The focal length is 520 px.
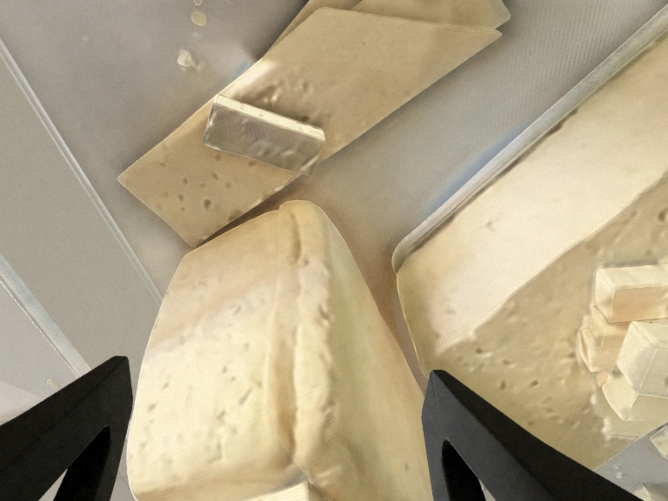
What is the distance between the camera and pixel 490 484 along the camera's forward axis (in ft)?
0.277

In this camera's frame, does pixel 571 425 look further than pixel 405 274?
No

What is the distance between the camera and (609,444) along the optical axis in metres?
0.238

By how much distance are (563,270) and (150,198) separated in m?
0.176

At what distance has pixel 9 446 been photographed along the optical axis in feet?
0.220

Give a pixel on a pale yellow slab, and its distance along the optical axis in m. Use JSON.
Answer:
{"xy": [300, 147], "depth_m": 0.217}

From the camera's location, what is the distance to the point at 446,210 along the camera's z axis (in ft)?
0.834

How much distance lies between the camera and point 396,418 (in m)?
0.222

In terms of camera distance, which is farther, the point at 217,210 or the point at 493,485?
the point at 217,210

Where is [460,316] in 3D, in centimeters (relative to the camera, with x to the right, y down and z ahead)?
(4.8, 2.5, 20.6)

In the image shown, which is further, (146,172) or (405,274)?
(405,274)

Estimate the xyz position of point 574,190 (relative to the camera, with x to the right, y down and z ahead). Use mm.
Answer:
(89, -23, 202)

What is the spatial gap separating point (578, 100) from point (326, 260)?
0.133 metres

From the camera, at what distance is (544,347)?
208mm

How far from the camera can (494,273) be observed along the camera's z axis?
206mm

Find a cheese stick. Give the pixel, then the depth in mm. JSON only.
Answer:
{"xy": [658, 352], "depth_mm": 162}

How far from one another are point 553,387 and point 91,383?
18.5 centimetres

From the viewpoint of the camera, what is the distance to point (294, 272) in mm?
196

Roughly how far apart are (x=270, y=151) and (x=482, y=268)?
0.324ft
